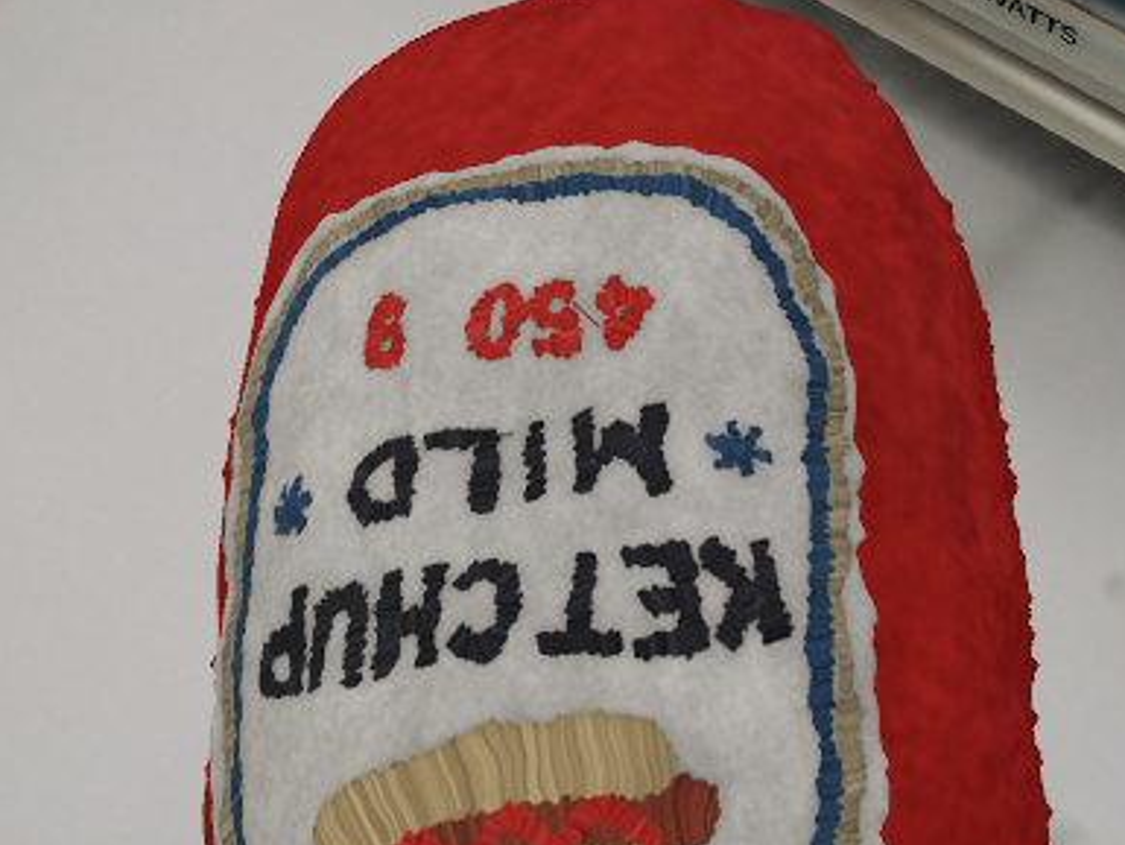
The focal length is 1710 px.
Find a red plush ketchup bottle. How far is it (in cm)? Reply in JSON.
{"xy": [600, 586], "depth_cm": 12.3}
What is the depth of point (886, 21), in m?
0.44
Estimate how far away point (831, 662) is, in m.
0.12
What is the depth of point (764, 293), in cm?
13.4
